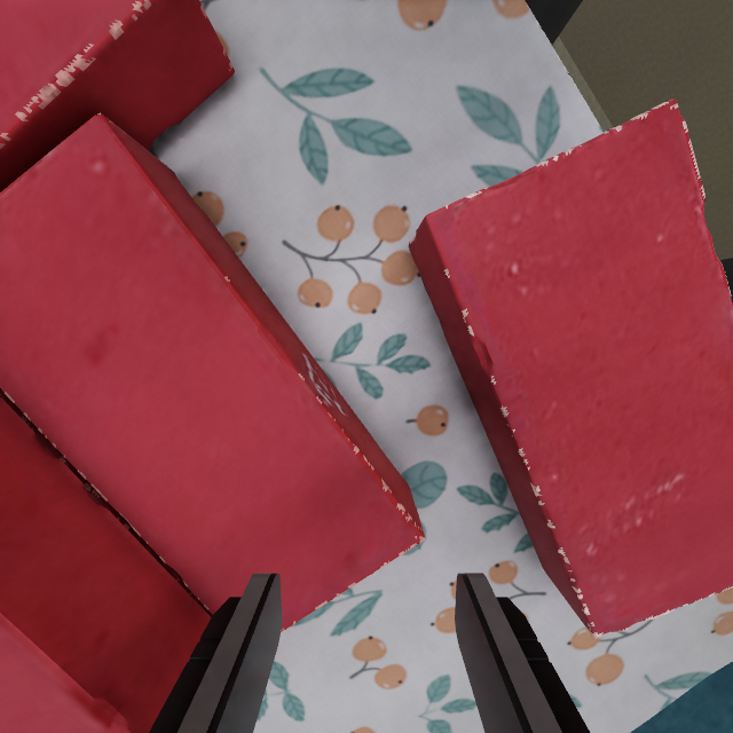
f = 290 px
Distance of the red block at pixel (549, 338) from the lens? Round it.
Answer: 0.13 m
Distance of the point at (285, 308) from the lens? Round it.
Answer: 0.18 m
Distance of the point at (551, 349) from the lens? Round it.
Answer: 0.13 m
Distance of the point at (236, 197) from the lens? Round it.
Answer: 0.17 m
